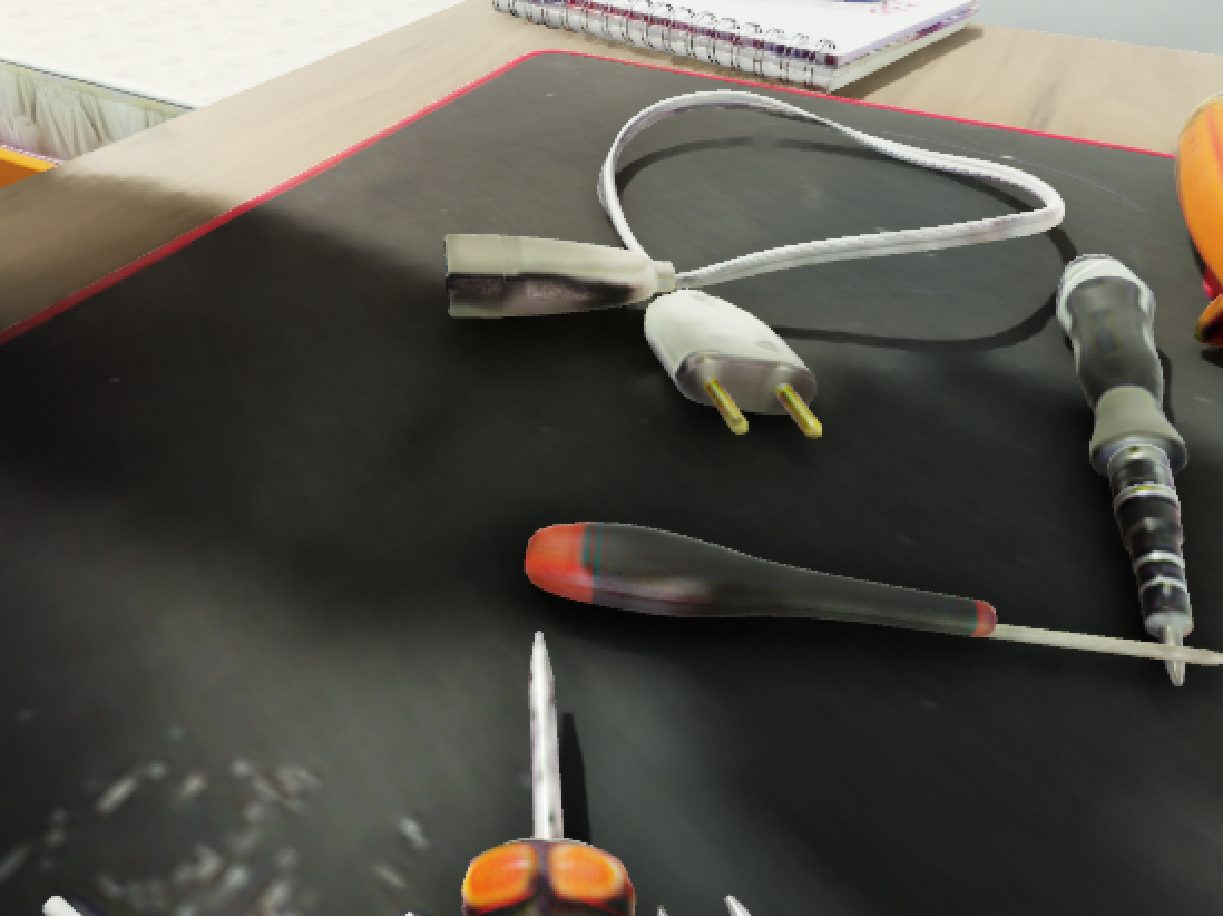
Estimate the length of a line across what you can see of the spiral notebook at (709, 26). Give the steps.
True span ≈ 23.4 cm
Opposite edges: (499, 11), (931, 43)
Span in the image = √((931 - 499)² + (43 - 11)²) = 433 px
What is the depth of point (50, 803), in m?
0.134
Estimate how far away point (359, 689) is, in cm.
15.0
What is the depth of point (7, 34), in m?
1.344
